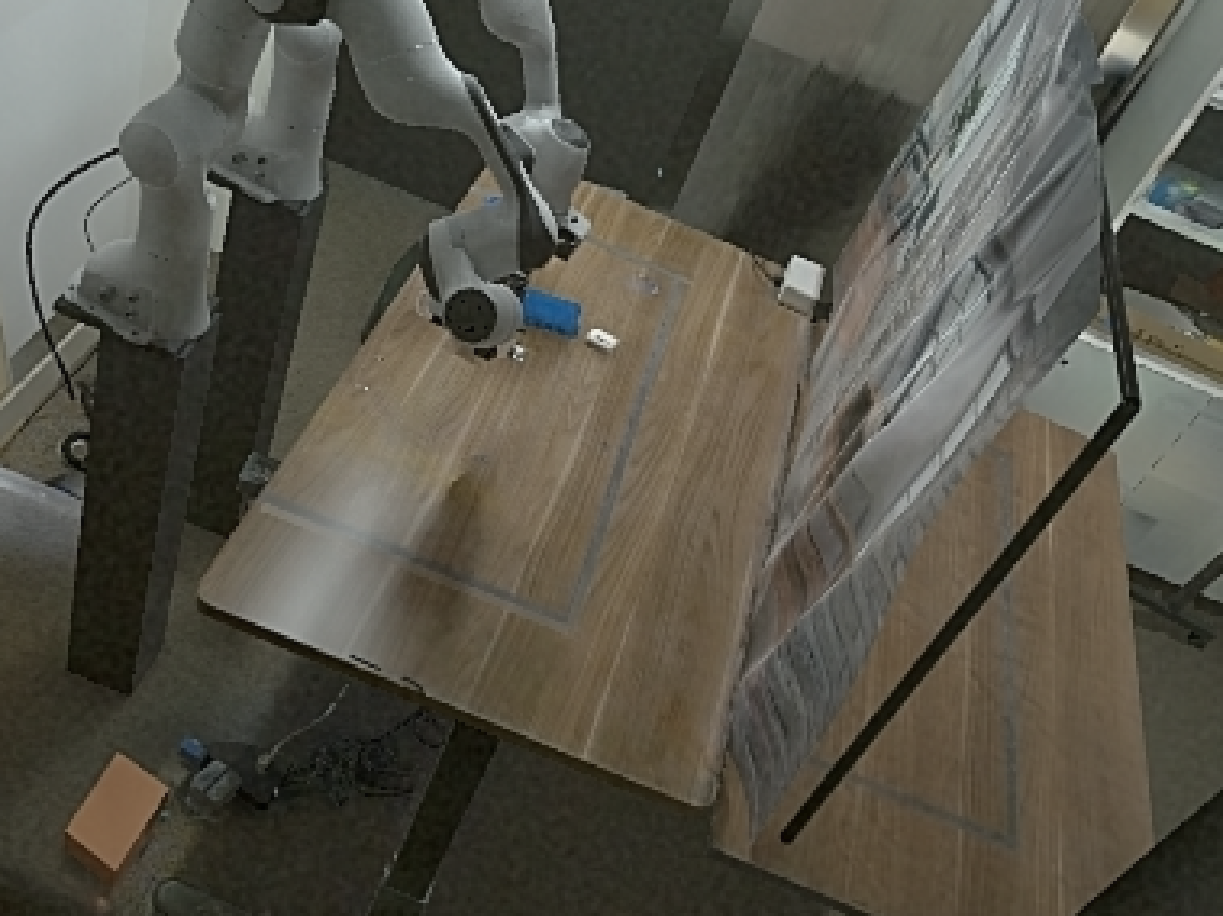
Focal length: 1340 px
The real width of the orange box @ 121,820 is about 13 centimetres.
Along the camera's viewing axis, the orange box @ 121,820 is 241 centimetres out.
Along its longest axis, the orange box @ 121,820 measures 21 centimetres.
